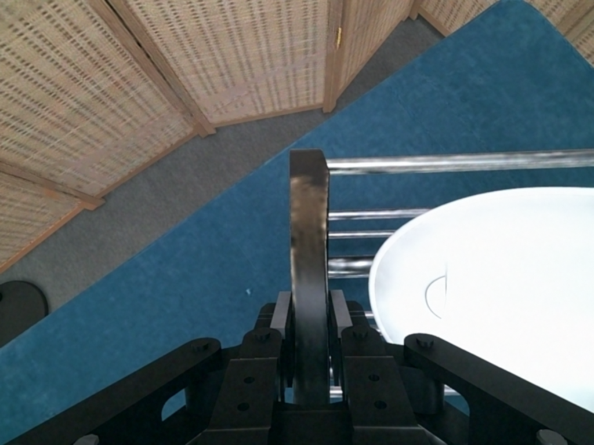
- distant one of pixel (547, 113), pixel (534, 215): pixel (547, 113)
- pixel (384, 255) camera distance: 7.2 inches
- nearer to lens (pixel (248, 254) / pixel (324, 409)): pixel (324, 409)
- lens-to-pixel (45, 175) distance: 41.8 inches
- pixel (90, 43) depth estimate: 30.9 inches
